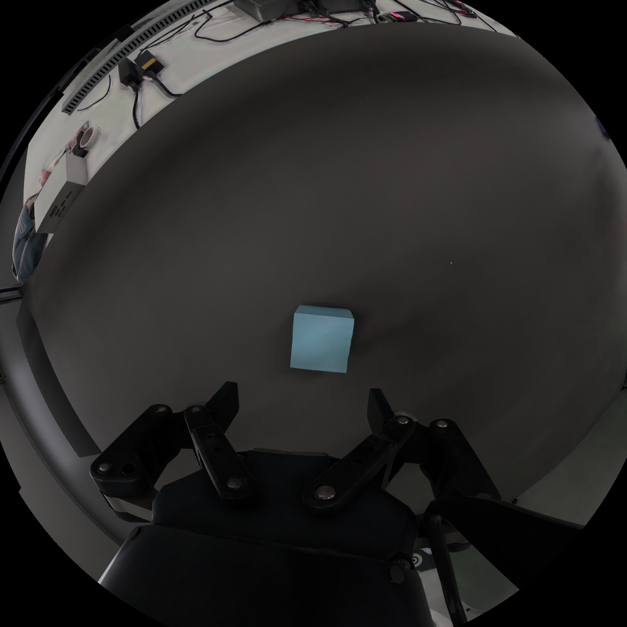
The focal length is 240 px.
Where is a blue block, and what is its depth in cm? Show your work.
Pixel: (316, 346)
Endpoints: (293, 336), (351, 341)
Span in the image = √((351 − 293)² + (341 − 336)²) = 58 px
Physical span ≈ 5.9 cm
Depth = focal length × physical span / span in the image = 240 × 5.9 / 58 = 24.4 cm
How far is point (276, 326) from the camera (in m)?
0.298
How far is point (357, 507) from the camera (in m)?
0.053
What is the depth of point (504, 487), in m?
0.346
